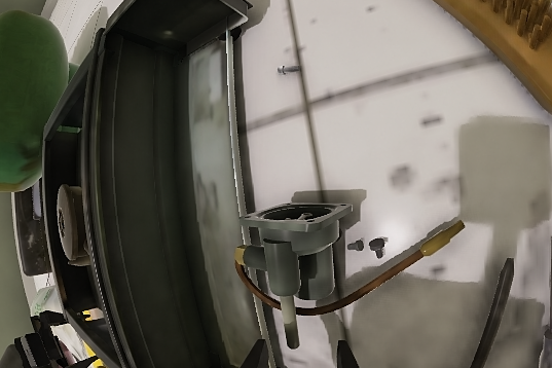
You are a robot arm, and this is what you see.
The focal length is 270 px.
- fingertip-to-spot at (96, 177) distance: 13.5 centimetres
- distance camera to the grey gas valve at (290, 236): 9.9 centimetres
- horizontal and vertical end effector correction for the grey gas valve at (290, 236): 0.4 centimetres to the left, 4.7 centimetres up
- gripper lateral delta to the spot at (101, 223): 10.9 centimetres to the left
